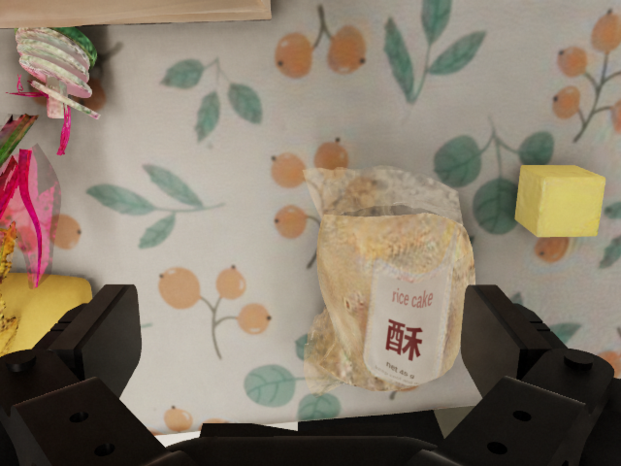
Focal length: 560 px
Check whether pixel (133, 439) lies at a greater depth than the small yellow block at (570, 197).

No

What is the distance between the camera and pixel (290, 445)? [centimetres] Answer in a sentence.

The camera sees pixel (290, 445) at a depth of 8.1 centimetres.

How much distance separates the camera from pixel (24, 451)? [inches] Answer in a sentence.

The distance between the lens and pixel (24, 451) is 3.2 inches.

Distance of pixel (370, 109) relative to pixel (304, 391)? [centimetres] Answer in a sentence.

Pixel (370, 109) lies at a distance from pixel (304, 391) of about 18.8 centimetres.

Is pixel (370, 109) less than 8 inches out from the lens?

No

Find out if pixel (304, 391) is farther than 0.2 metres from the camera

Yes

